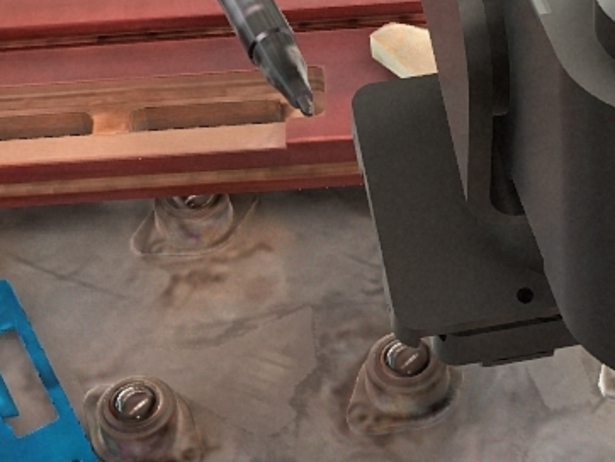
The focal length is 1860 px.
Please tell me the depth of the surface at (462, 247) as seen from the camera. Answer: In this image, the depth of the surface at (462, 247) is roughly 437 mm.
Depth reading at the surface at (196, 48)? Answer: The depth of the surface at (196, 48) is 628 mm.
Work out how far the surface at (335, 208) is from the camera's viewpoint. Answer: The depth of the surface at (335, 208) is 628 mm.
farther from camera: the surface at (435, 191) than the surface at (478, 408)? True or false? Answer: false
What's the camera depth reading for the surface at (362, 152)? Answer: The range from the camera to the surface at (362, 152) is 447 mm.
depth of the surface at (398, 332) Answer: In camera coordinates, the surface at (398, 332) has a depth of 436 mm.
